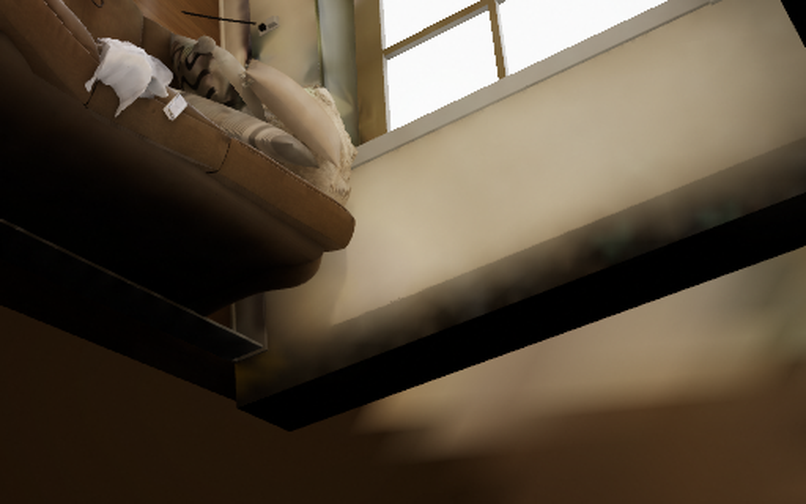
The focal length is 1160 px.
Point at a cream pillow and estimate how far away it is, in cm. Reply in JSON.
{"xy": [258, 76], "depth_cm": 402.3}
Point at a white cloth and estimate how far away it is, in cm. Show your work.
Pixel: (126, 81)
Edge pixels: (121, 109), (137, 47)
Apparent size = √((137 − 121)² + (109 − 47)²) = 64 px
Physical size ≈ 18.5 cm
Distance from the camera = focal length × physical size ÷ apparent size = 1160 × 18.5 ÷ 64 = 335.3 cm
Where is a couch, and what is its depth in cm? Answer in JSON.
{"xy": [144, 115], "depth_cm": 343.5}
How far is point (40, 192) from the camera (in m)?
3.703
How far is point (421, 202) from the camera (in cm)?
462.2
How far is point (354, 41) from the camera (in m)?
5.625
